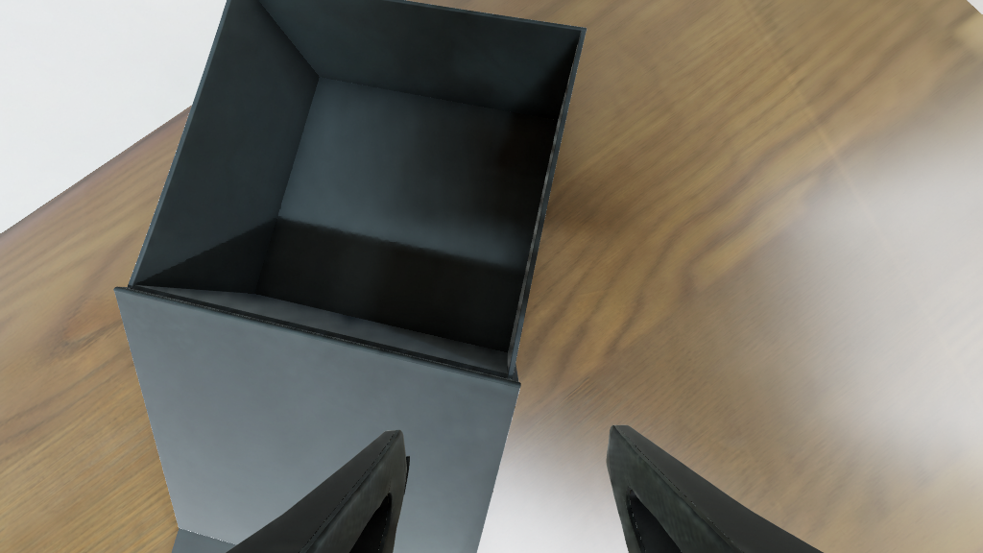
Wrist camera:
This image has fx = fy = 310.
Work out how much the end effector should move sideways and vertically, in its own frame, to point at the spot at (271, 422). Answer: 0.12 m left, 0.06 m down
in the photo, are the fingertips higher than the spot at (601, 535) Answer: Yes
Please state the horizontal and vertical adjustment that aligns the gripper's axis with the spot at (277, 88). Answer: 0.15 m left, 0.13 m up
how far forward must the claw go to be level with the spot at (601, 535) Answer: 0.08 m
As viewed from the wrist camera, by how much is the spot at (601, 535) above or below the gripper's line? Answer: 0.16 m down
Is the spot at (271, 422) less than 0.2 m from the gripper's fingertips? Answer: Yes
